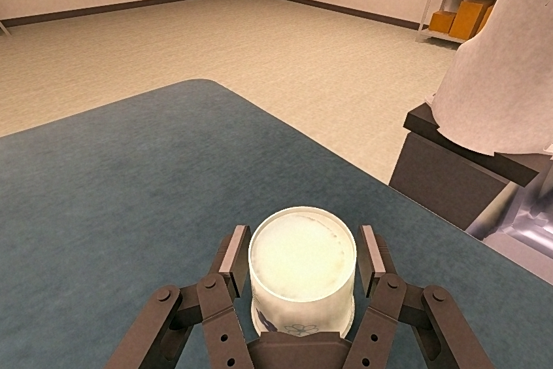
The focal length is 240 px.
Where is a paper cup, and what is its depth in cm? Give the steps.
Location: (284, 287)
Opposite edges: (249, 270), (354, 273)
Size in the image = √((354 - 249)² + (273 - 270)²) = 105 px
Real size ≈ 4.9 cm
Distance = focal length · real size / size in the image = 240 · 4.9 / 105 = 11.2 cm
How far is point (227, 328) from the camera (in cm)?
8.7
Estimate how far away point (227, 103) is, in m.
0.395
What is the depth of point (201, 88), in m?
0.428
